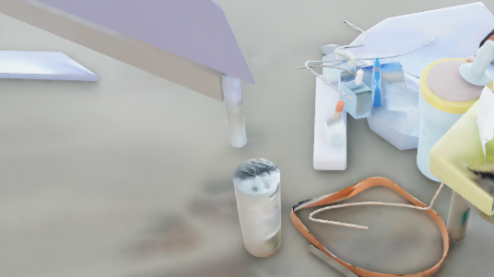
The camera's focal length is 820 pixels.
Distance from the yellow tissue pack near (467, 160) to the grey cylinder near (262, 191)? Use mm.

Around 259 millimetres.

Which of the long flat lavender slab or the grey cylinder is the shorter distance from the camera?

The grey cylinder.

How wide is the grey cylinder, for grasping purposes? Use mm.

Around 58 millimetres.

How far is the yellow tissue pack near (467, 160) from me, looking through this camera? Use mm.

Around 982 millimetres.

